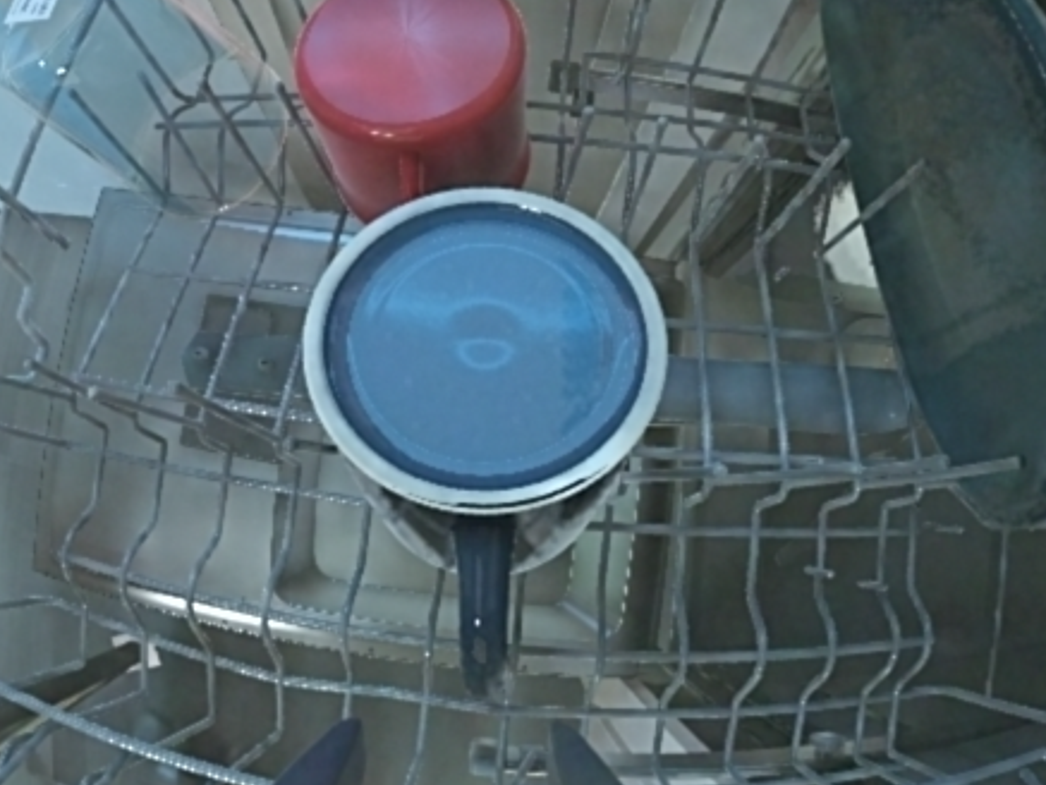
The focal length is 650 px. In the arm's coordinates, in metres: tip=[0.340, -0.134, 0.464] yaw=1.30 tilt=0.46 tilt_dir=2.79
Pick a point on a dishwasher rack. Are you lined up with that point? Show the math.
Dishwasher rack: at (726, 396)
Spot straight below the gripper: (459, 541)
Error right in the image ≈ 0.106 m
Error up in the image ≈ 0.088 m
Image right, in the arm's axes = (cos(yaw), sin(yaw)) = (cos(1.30), sin(1.30)) = (0.267, 0.964)
Image up, in the arm's axes = (-sin(yaw), cos(yaw)) = (-0.964, 0.267)
Move = error right * image right + error up * image up = 0.106 * (0.267, 0.964) + 0.088 * (-0.964, 0.267) = (-0.057, 0.126) m
Target = tip + move = (0.340, -0.134) + (-0.057, 0.126) = (0.283, -0.008) m
Distance to move = sqrt((-0.057)^2 + 0.126^2) = 0.138 m
Lined up (within 0.02 m)? 0.138 >= 0.02, so no
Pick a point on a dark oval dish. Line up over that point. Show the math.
Dark oval dish: at (1004, 132)
Spot straight below the gripper: (459, 541)
Error right in the image ≈ 0.139 m
Error up in the image ≈ 0.133 m
Image right, in the arm's axes = (cos(yaw), sin(yaw)) = (cos(1.30), sin(1.30)) = (0.267, 0.964)
Image up, in the arm's axes = (-sin(yaw), cos(yaw)) = (-0.964, 0.267)
Move = error right * image right + error up * image up = 0.139 * (0.267, 0.964) + 0.133 * (-0.964, 0.267) = (-0.091, 0.170) m
Target = tip + move = (0.340, -0.134) + (-0.091, 0.170) = (0.249, 0.036) m
Distance to move = sqrt((-0.091)^2 + 0.170^2) = 0.193 m
Lined up to begin with (within 0.02 m)? 0.193 >= 0.02, so no
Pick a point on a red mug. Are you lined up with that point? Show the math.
Red mug: at (379, 70)
Spot straight below the gripper: (459, 541)
Error right in the image ≈ -0.027 m
Error up in the image ≈ 0.179 m
Image right, in the arm's axes = (cos(yaw), sin(yaw)) = (cos(1.30), sin(1.30)) = (0.267, 0.964)
Image up, in the arm's axes = (-sin(yaw), cos(yaw)) = (-0.964, 0.267)
Move = error right * image right + error up * image up = -0.027 * (0.267, 0.964) + 0.179 * (-0.964, 0.267) = (-0.180, 0.022) m
Target = tip + move = (0.340, -0.134) + (-0.180, 0.022) = (0.160, -0.112) m
Distance to move = sqrt((-0.180)^2 + 0.022^2) = 0.181 m
Lined up (within 0.02 m)? 0.181 >= 0.02, so no
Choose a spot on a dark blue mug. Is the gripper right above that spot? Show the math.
Dark blue mug: at (422, 321)
Spot straight below the gripper: (459, 541)
Error right in the image ≈ -0.009 m
Error up in the image ≈ 0.092 m
Image right, in the arm's axes = (cos(yaw), sin(yaw)) = (cos(1.30), sin(1.30)) = (0.267, 0.964)
Image up, in the arm's axes = (-sin(yaw), cos(yaw)) = (-0.964, 0.267)
Move = error right * image right + error up * image up = -0.009 * (0.267, 0.964) + 0.092 * (-0.964, 0.267) = (-0.091, 0.016) m
Target = tip + move = (0.340, -0.134) + (-0.091, 0.016) = (0.249, -0.118) m
Distance to move = sqrt((-0.091)^2 + 0.016^2) = 0.092 m
Lined up (within 0.02 m)? 0.092 >= 0.02, so no
